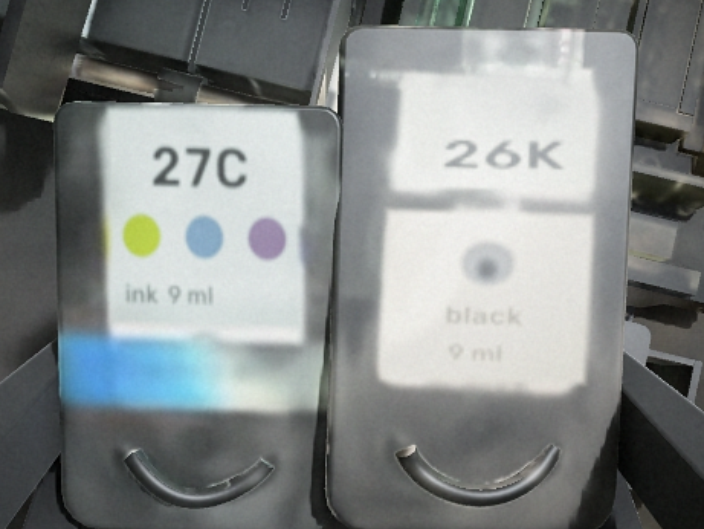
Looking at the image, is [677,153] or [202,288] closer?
[202,288]

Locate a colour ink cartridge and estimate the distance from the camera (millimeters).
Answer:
[197, 369], 84 millimeters

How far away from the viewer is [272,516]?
8.7cm

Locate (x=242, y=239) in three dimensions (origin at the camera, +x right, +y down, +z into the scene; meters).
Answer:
(-0.012, -0.003, 0.082)

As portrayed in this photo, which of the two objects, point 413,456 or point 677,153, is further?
point 677,153

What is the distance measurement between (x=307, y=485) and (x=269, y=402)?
0.011 meters

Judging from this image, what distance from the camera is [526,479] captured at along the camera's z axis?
0.081 meters

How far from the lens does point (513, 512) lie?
0.082 metres

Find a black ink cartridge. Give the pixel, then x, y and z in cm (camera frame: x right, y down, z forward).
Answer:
[475, 210], at (1.4, -0.6, 8.3)

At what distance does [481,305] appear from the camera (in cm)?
8.2

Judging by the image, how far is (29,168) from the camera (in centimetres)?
19.0

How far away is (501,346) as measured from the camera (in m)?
0.082

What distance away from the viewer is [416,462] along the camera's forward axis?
81 mm

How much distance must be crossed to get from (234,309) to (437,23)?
0.109 metres

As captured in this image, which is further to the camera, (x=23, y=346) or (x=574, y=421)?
(x=23, y=346)

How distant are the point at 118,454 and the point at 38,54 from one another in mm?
87

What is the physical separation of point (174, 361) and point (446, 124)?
41 mm

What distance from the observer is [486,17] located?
16.5cm

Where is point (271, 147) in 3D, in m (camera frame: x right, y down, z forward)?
(-0.009, -0.013, 0.081)
